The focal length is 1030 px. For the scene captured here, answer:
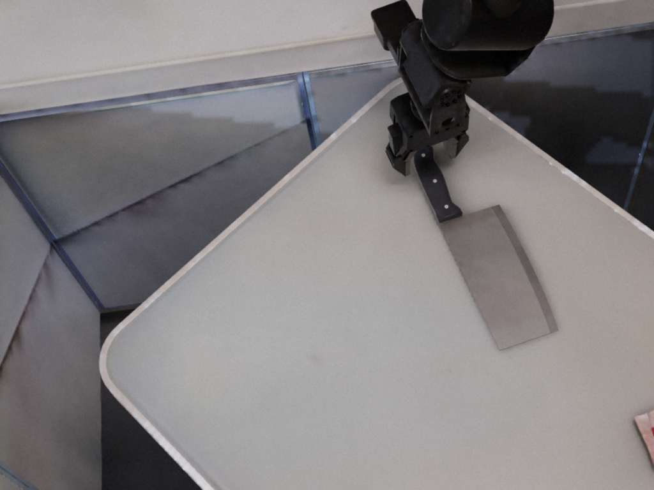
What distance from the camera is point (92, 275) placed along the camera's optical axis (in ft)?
6.001

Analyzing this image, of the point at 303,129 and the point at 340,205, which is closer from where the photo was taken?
the point at 340,205

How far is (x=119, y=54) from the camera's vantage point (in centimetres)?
133.8

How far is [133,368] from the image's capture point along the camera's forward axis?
1.256 meters

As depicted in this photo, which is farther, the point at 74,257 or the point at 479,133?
the point at 74,257

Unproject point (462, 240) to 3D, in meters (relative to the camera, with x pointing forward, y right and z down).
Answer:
(1.286, 0.168, -0.006)

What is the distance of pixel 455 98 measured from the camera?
110.5 cm

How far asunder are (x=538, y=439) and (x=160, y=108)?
0.673 m

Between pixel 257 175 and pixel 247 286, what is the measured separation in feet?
1.143

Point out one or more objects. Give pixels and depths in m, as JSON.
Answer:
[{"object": "cleaver", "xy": [492, 256], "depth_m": 1.274}]

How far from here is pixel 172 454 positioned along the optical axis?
1201 millimetres

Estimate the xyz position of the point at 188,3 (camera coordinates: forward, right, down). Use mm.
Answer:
(1370, -184, -321)

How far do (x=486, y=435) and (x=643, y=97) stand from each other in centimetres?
63.3

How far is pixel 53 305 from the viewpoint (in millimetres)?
1668

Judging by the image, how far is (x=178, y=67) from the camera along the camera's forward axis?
1.333m

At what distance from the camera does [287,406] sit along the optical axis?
121.6cm

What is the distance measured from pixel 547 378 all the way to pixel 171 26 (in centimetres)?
65.6

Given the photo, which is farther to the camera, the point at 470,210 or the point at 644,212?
the point at 644,212
